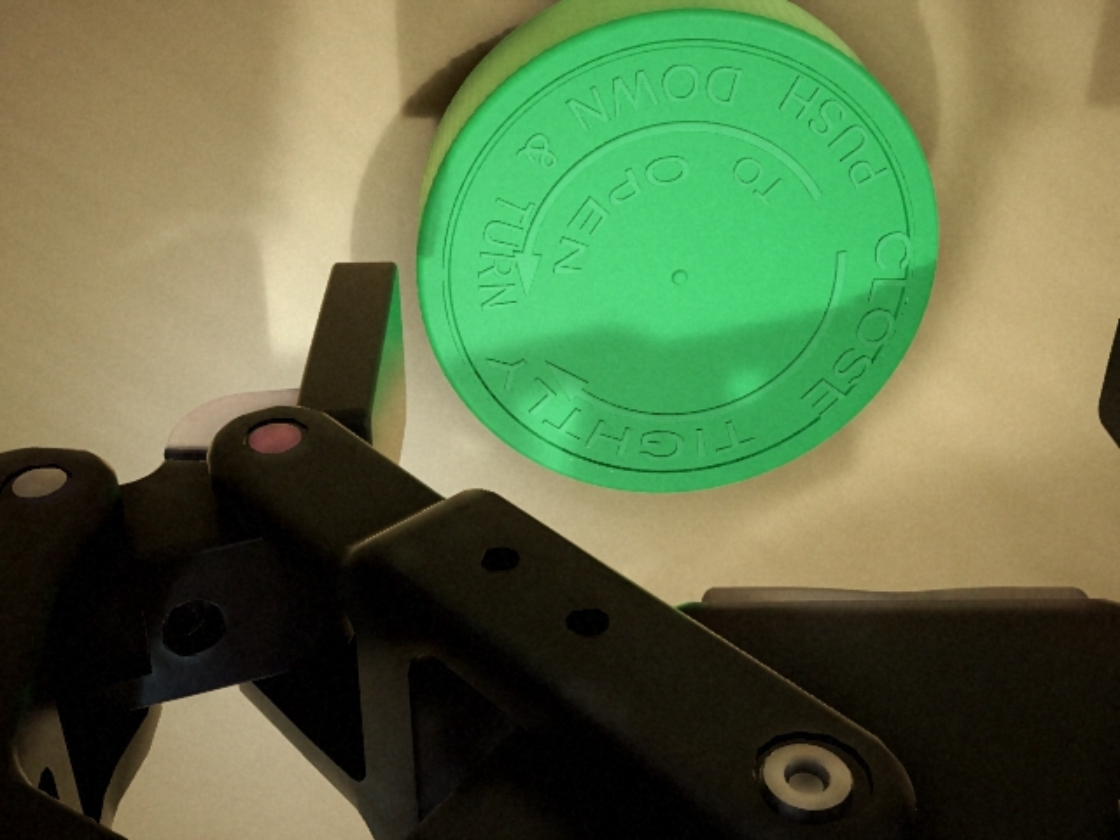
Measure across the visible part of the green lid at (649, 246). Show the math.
Real size: about 6.9 cm
Edge pixels: (416, 246), (937, 246)
Size in the image = 937 - 416 = 521 px
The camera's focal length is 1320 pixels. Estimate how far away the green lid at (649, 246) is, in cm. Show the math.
Depth = focal length * real size / size in the image = 1320 * 6.9 / 521 = 17.5 cm
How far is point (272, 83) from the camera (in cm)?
17.8
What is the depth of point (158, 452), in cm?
20.6
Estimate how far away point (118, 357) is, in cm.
19.7
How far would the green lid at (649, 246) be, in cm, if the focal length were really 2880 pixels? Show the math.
Depth = focal length * real size / size in the image = 2880 * 6.9 / 521 = 38.1 cm
